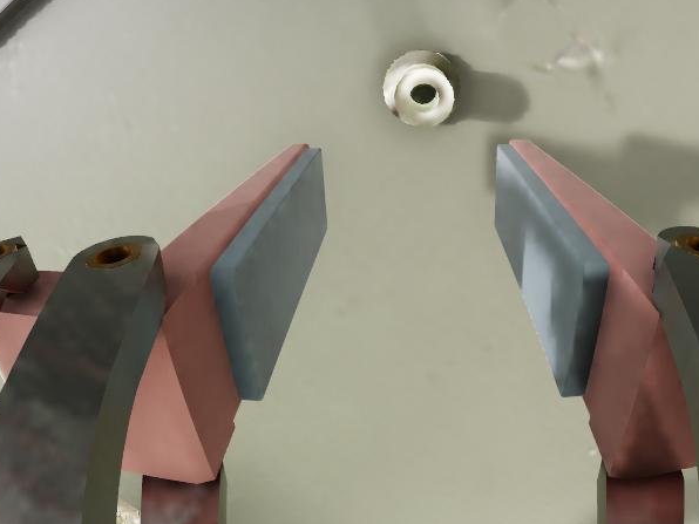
[request] Guess how far the point at (243, 505) is from the lens.
[reply] 25.9 centimeters
[request] What's the camera depth reading for the point at (327, 74)?
[reply] 15.0 centimeters
[request] Can you tell me whether the point at (124, 143) or the point at (543, 256) is closer to the camera?
[reply] the point at (543, 256)
[request] From the camera's point of view, is the point at (521, 379) more than 49 centimeters away?
[reply] no
[request] Tell me the distance between the point at (124, 143) and the point at (306, 266).
[reply] 11.7 centimeters
[request] What distance is there between the point at (243, 505) and the point at (521, 379)?
[reply] 17.3 centimeters
